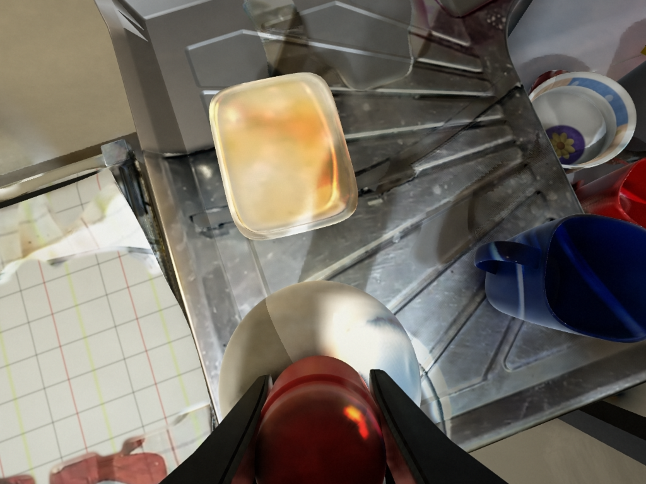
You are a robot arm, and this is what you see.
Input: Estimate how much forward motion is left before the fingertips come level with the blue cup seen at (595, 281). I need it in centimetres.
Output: 17.2 centimetres.
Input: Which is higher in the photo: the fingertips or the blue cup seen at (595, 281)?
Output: The blue cup seen at (595, 281).
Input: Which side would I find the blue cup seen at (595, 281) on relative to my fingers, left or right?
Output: Right.
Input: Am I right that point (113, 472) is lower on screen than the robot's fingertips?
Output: Yes.
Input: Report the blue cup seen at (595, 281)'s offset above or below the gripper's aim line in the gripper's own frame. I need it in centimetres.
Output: Down: 5.9 centimetres.
